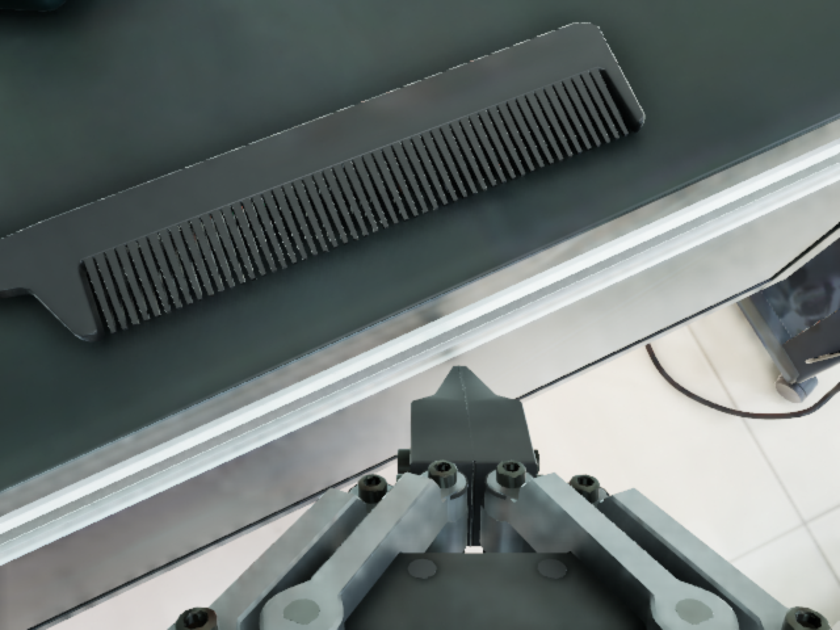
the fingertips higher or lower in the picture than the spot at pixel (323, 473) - Higher.
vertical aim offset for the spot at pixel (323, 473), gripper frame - Down: 2.8 inches.
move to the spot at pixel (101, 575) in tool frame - Left: 4.7 inches, then down: 3.7 inches, then forward: 1.0 inches.
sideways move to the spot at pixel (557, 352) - Right: 1.5 inches.
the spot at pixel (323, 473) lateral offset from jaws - Left: 1.8 inches.
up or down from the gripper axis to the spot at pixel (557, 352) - Down.
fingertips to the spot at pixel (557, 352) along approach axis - 2.4 inches.
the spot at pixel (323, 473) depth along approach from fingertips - 2.1 inches.
